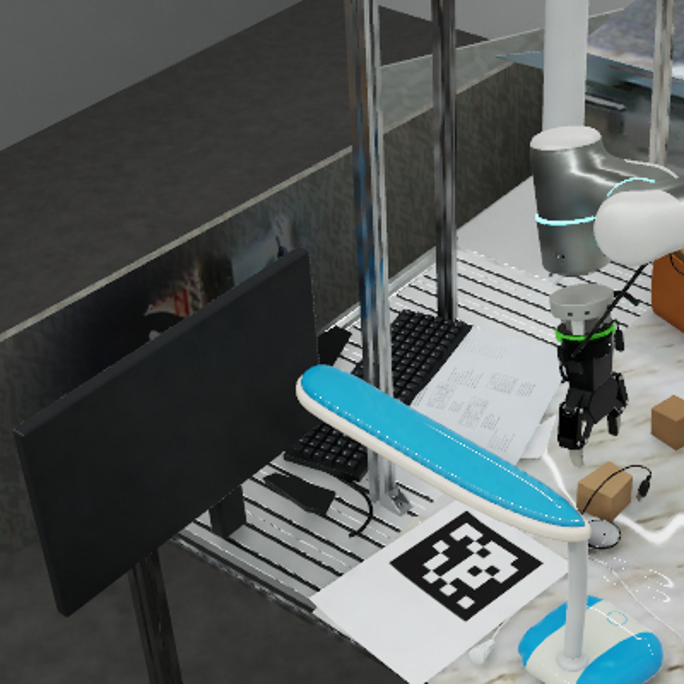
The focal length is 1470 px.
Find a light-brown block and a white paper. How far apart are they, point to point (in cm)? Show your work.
Light-brown block: pixel (672, 430), depth ≈ 229.6 cm
White paper: pixel (465, 560), depth ≈ 211.8 cm
Offset in the image plane ≈ 36.6 cm
Depth offset = 229.6 - 211.8 = 17.8 cm
Straight-line distance = √(offset in the image plane² + depth offset²) = √(36.6² + 17.8²) = 40.7 cm
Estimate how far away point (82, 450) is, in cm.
181.1
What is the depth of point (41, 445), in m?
1.75
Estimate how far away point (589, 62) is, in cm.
343.2
